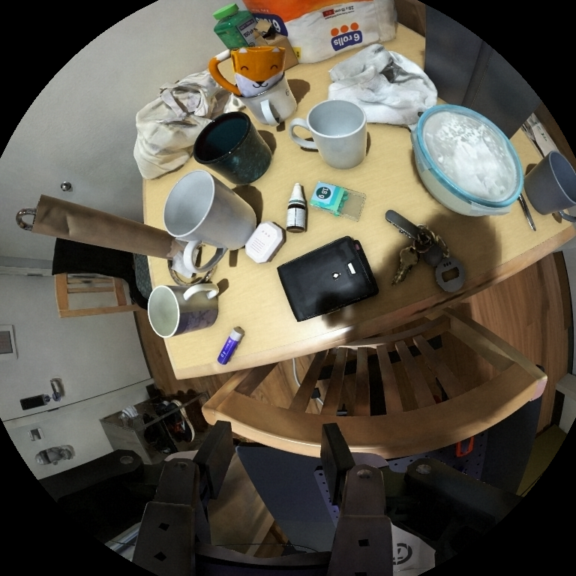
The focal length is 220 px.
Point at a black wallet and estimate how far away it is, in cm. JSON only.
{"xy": [333, 276], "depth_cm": 26.4}
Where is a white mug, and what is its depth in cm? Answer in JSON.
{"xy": [280, 94], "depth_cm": 25.9}
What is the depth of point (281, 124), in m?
0.32
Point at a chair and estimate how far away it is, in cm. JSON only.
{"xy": [509, 394], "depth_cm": 13.1}
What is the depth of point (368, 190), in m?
0.28
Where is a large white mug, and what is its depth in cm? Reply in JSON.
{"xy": [198, 202], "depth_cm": 29.0}
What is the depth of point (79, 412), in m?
0.79
